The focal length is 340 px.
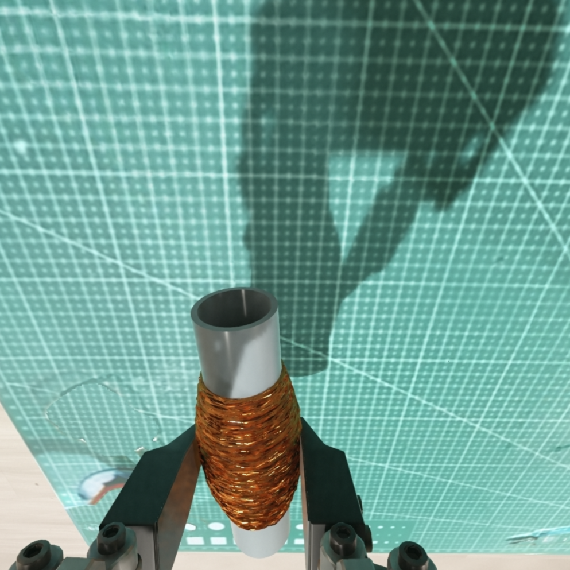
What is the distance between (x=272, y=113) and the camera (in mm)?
123

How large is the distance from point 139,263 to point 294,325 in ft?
0.258

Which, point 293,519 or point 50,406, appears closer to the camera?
point 50,406

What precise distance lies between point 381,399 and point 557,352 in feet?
0.315

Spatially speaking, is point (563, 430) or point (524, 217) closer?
point (524, 217)

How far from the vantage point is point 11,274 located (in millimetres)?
154

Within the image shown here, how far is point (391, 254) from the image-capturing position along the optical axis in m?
0.152

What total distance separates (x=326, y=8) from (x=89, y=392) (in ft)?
0.696

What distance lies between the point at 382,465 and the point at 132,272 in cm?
20.4

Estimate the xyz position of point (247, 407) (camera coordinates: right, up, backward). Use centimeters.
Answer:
(-1.1, -3.5, -9.7)

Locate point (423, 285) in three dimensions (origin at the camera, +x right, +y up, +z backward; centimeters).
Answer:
(6.5, 0.0, -16.1)

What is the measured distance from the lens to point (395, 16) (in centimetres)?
10.9

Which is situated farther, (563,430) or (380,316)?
(563,430)

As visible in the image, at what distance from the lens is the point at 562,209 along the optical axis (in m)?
0.143

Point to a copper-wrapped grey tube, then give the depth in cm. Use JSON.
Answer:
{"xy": [241, 361], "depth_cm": 9.1}

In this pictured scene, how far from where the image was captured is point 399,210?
0.142m

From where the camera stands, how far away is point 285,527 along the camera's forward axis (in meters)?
0.135

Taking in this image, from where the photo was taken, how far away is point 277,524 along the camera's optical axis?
129mm
